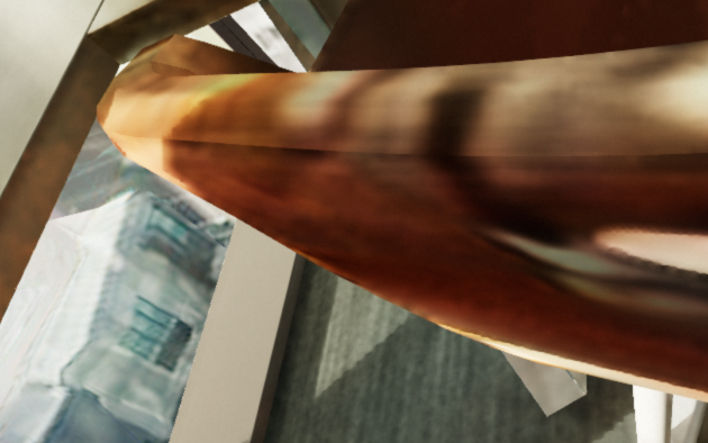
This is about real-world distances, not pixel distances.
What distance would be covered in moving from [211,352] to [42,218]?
995 millimetres

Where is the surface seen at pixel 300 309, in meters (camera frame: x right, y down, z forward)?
(-0.096, 0.158, 1.319)

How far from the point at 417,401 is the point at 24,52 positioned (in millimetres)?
765

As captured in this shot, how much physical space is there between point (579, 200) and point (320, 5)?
18.37 inches

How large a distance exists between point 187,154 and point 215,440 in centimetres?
106.1

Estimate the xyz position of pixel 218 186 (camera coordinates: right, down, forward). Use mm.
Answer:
(-49, -13, 267)

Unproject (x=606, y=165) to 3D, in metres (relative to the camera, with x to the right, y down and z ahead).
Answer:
(0.049, -0.011, 0.143)

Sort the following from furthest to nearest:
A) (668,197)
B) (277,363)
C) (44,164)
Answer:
(277,363) > (44,164) > (668,197)

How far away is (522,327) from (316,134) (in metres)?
0.196

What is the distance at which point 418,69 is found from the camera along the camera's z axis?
189mm

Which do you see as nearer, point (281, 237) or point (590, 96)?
point (590, 96)

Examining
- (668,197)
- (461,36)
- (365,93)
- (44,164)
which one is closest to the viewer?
(668,197)

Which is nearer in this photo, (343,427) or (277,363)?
(343,427)

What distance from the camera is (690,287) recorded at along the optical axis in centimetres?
19.8

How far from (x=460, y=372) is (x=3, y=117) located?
77.4 cm

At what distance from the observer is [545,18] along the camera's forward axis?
2.091ft

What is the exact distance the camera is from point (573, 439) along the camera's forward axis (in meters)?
0.914

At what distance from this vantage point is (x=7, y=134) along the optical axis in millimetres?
414

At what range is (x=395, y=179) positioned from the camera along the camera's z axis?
0.184 metres

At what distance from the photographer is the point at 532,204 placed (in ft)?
0.537

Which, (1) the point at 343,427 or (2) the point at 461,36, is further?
(1) the point at 343,427

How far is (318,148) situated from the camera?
193mm

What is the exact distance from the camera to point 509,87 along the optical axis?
16.1 centimetres
